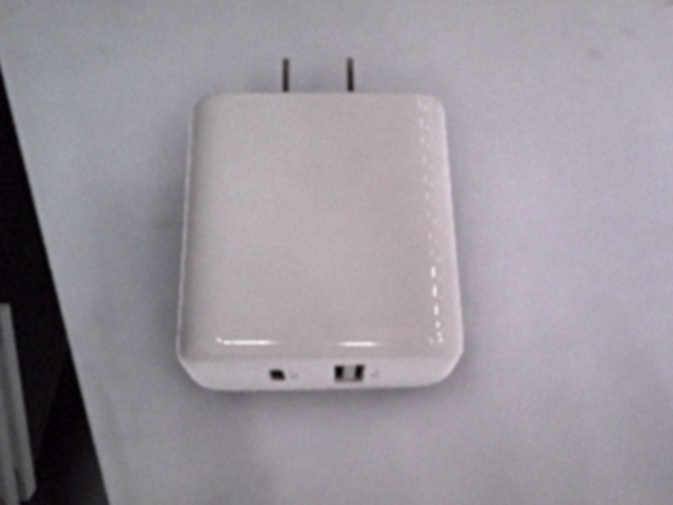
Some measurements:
Answer this for the image: the surface at x=161, y=88 closer to the camera than the white usb wall charger seen at x=324, y=288? Reply YES or NO.
=> NO.
Range to the surface at x=80, y=274 in m? No need to be exact.
=> Approximately 0.15 metres.
The surface at x=495, y=350 is how far from the camera in m? No need to be exact.
=> Around 0.15 metres.
Find the depth of the surface at x=229, y=389. Answer in m. No need to be exact.
=> It's about 0.14 metres away.
